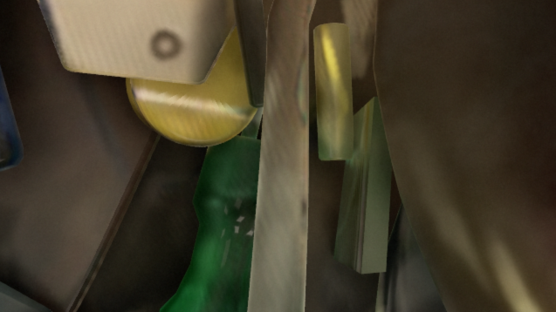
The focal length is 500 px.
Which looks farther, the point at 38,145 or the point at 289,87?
the point at 38,145

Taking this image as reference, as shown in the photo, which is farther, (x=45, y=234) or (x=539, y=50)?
(x=45, y=234)

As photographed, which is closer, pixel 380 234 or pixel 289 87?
pixel 289 87

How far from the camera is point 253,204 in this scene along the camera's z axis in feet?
0.421

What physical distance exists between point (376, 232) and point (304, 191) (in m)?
0.034

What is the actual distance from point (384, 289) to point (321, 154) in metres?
0.042

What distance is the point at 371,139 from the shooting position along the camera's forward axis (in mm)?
128

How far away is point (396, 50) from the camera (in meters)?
0.114

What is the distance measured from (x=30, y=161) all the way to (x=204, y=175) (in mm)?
45

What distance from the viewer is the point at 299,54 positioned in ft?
0.346

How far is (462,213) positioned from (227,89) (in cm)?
6.4

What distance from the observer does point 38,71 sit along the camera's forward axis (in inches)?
5.17

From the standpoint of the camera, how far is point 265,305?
95 mm

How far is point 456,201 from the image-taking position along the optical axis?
10.3 cm

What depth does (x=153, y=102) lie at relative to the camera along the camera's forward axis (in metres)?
0.120

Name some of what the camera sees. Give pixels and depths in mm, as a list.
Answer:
- small yellow cylinder [332,71]: 148 mm

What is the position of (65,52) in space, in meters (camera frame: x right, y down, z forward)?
(-0.048, -0.024, 0.115)

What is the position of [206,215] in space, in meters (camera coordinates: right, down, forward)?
(-0.019, 0.016, 0.131)
